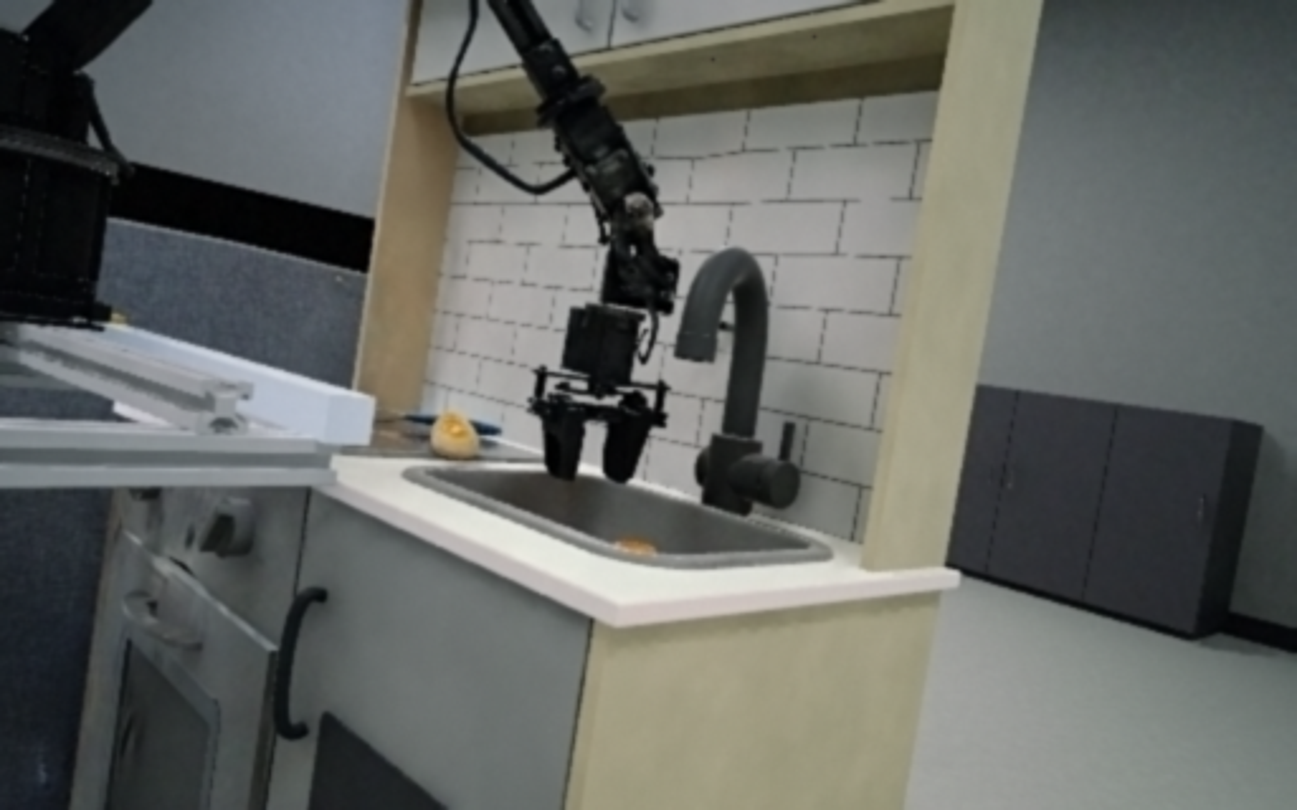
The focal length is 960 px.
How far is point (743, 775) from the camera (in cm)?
46.6
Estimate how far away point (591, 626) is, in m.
0.397
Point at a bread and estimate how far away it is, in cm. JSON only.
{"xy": [449, 436], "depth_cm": 68.6}
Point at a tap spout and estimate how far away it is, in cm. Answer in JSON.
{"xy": [697, 320], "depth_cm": 56.3}
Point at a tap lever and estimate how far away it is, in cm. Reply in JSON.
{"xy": [781, 479], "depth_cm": 62.3}
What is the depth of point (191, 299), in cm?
102.2
